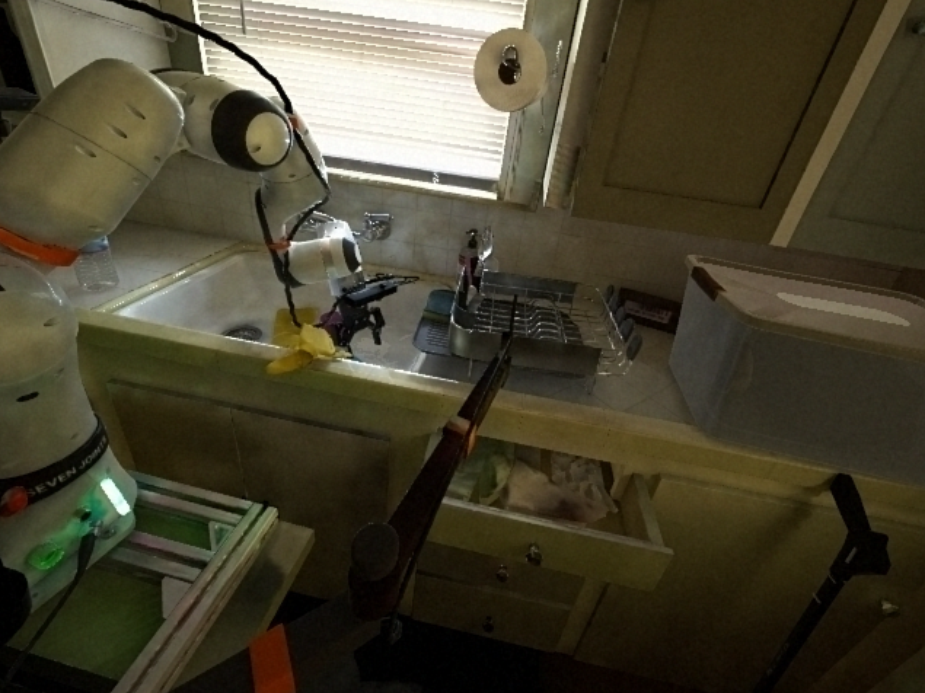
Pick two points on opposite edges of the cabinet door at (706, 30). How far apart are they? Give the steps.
Real span ≈ 41.3 cm
Edges: (619, 9), (854, 66)
Apparent span = sqrt((854 - 619)^2 + (66 - 9)^2) = 242 px
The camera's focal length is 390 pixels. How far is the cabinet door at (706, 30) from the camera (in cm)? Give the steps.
Distance = focal length * real span / apparent span = 390 * 41.3 / 242 = 66.6 cm
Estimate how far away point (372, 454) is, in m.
0.85
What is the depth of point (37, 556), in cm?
44.5
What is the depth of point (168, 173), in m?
1.26
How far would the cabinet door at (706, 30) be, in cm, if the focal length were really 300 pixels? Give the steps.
Distance = focal length * real span / apparent span = 300 * 41.3 / 242 = 51.2 cm
